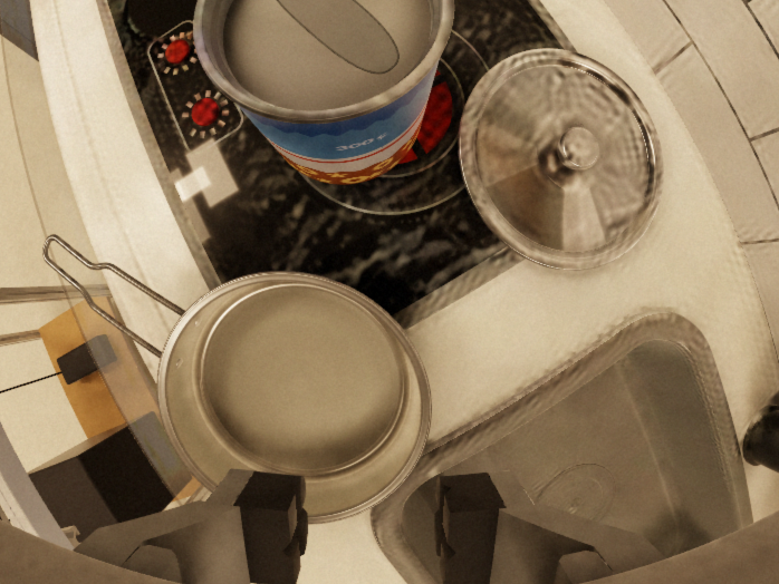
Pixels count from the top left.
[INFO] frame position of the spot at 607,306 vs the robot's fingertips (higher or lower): Higher.
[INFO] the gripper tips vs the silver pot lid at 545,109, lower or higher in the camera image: Lower.
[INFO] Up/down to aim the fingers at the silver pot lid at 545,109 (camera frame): Up.
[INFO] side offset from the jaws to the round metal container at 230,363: Left by 6 centimetres.
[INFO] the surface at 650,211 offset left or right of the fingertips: Right by 12 centimetres.
